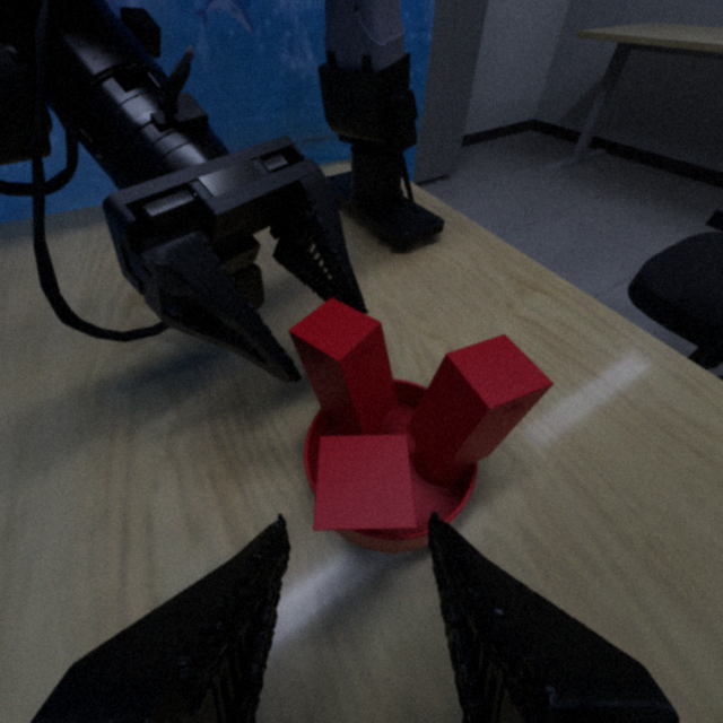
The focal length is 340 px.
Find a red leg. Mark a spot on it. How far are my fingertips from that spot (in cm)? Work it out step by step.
Where the fingertips would meet: at (359, 530), depth ≈ 13.2 cm
Red leg: at (375, 501), depth ≈ 11.9 cm
Ahead = object depth - fingertip depth = 11.9 - 13.2 = -1.3 cm
Right of the fingertips ≈ 0.6 cm
Down from the fingertips ≈ -1.7 cm
Distance = sqrt(ahead^2 + right^2 + down^2) = sqrt((-1.3)^2 + 0.6^2 + (-1.7)^2) = 2.2 cm
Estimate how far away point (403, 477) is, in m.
0.12
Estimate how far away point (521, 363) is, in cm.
16.0
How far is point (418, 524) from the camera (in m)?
0.19
